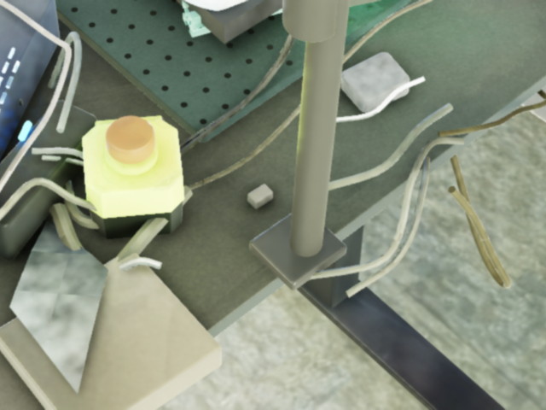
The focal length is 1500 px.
[request] Distance of the stop button @ (130,191) from the lens? Tell me briefly.
[reply] Maybe 1185 millimetres.
[request] Estimate the camera's range to the flat rectangular slab @ (169,347). Tell me briefly.
[reply] 1147 millimetres from the camera.
[request] Camera distance of point (414,175)? Tell me briefly.
[reply] 1232 millimetres, roughly.
[request] How much greater is the camera distance to point (408,342) than to the sheet @ (63,308)? Tell me briefly.
[reply] About 843 millimetres further away.
[request] Looking at this photo, what's the depth of point (199,138)? Tell me briefly.
[reply] Somewhere near 1274 millimetres.
[request] Could you work out the distance between the sheet @ (63,308) and the stop button @ (130,191)? Tell me briefly.
[reply] I get 106 millimetres.
